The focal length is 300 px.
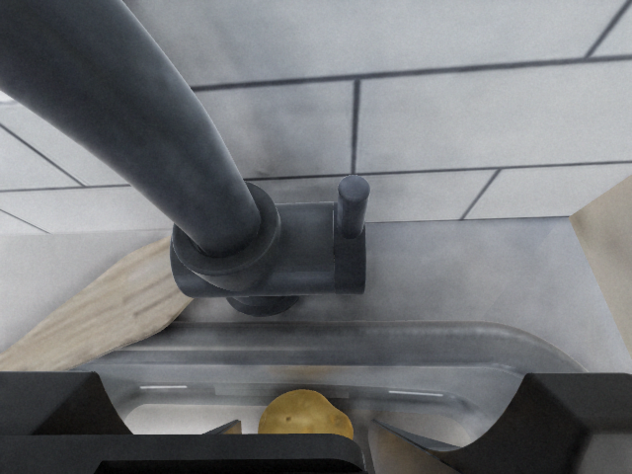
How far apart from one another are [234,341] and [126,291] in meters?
0.05

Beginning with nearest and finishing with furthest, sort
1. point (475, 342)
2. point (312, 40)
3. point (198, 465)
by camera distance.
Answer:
1. point (198, 465)
2. point (312, 40)
3. point (475, 342)

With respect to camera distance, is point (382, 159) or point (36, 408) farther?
point (382, 159)

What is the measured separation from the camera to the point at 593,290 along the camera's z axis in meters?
0.11

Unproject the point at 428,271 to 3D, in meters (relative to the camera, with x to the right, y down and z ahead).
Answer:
(0.046, 0.014, 0.122)

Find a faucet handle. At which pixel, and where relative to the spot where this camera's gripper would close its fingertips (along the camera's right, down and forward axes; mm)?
(350,232), offset (15, -91, -56)

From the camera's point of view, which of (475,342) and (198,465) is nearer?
(198,465)

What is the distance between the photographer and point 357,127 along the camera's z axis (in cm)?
8.1

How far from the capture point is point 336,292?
3.80 inches

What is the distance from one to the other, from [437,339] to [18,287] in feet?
0.60

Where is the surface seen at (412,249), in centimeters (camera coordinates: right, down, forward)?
(4.1, 0.5, 12.6)

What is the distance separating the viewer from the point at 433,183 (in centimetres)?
10.5

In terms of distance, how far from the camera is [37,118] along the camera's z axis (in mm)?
79

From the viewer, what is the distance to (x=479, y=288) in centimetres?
11.7

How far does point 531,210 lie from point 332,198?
83mm

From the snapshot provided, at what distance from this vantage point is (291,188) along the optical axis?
10.8cm

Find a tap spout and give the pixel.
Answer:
(93, 88)

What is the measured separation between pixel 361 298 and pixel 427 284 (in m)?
0.03

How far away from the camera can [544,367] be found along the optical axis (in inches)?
3.89
